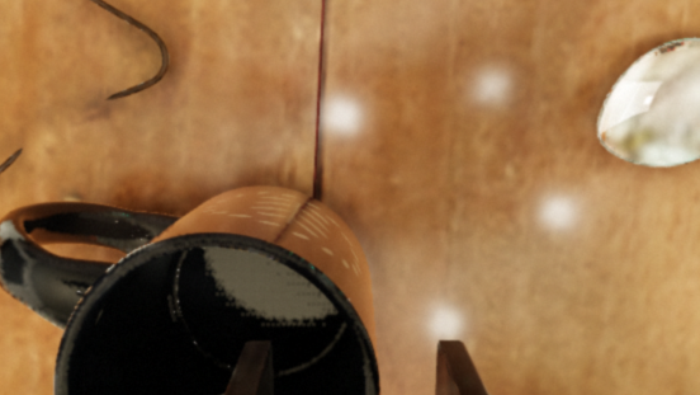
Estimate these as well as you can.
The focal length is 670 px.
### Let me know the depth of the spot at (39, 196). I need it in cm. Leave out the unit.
26.1

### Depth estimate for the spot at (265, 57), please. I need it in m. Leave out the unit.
0.252

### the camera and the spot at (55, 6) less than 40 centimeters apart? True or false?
true

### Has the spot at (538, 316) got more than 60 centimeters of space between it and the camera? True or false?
false

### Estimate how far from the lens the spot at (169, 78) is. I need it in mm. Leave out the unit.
253

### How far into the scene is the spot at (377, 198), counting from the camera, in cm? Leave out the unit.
26.0

